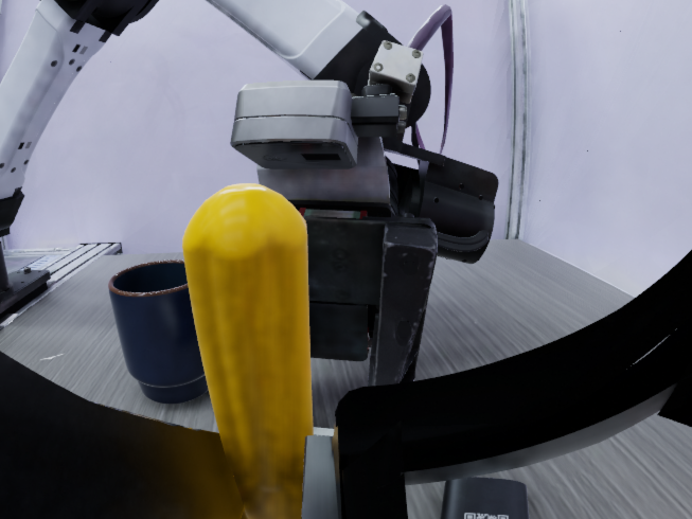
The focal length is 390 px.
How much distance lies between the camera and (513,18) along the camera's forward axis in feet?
1.904

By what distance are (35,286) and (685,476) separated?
2.028 feet

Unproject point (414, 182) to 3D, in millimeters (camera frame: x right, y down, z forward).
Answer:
(48, -53, 263)

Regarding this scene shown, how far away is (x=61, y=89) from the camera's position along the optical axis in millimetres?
251

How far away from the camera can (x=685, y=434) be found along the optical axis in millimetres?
163

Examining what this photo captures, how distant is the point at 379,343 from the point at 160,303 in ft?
0.398

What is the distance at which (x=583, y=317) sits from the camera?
1.107 ft

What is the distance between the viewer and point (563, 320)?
13.17 inches

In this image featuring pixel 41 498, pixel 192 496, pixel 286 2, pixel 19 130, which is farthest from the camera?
pixel 19 130

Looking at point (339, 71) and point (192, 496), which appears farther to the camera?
point (339, 71)

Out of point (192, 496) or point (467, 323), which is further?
point (467, 323)

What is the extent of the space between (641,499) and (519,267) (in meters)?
0.386

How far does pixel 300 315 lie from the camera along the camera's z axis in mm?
48

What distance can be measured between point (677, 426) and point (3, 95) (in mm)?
571

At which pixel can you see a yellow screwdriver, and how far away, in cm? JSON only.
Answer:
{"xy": [230, 268], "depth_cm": 4.1}

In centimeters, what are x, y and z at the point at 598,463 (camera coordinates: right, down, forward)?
(13.9, 11.4, 16.3)

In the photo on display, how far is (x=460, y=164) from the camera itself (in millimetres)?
245

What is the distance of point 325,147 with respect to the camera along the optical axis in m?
0.127
